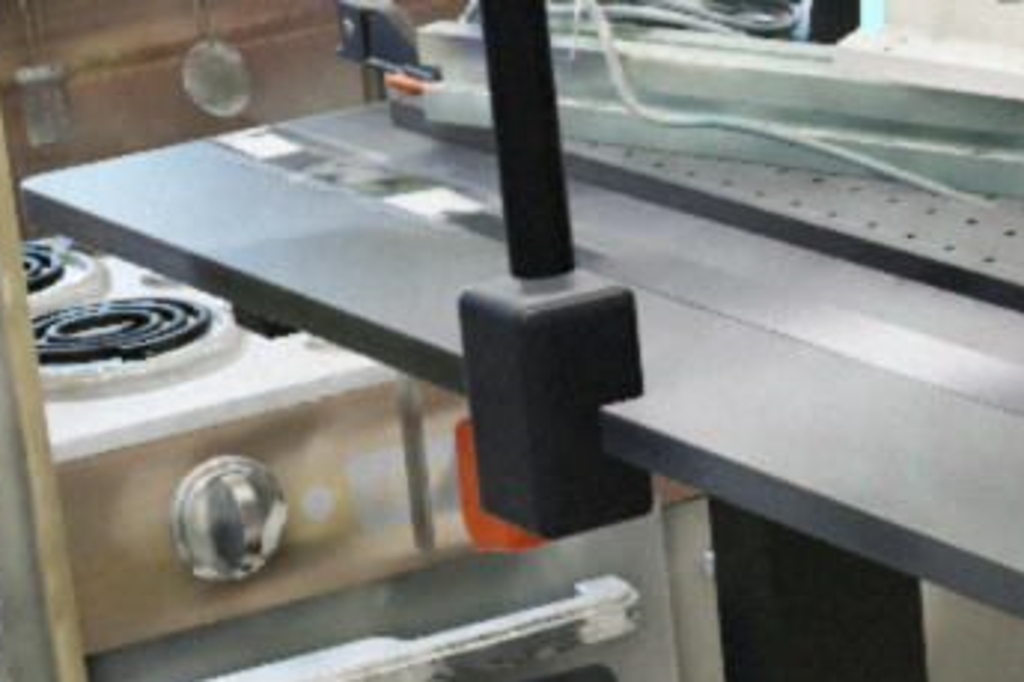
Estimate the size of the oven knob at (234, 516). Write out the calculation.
Physical span ≈ 5.1 cm
Endpoints: (192, 559), (270, 481)
Span in the image = √((270 - 192)² + (559 - 481)²) = 110 px
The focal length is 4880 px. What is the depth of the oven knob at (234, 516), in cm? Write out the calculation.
Distance from the camera = focal length · physical span / span in the image = 4880 · 5.1 / 110 = 226.3 cm
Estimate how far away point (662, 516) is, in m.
2.333
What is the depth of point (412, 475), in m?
2.168
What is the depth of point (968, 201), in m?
1.755
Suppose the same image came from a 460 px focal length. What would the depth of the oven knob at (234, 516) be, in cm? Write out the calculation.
Distance from the camera = focal length · physical span / span in the image = 460 · 5.1 / 110 = 21.3 cm
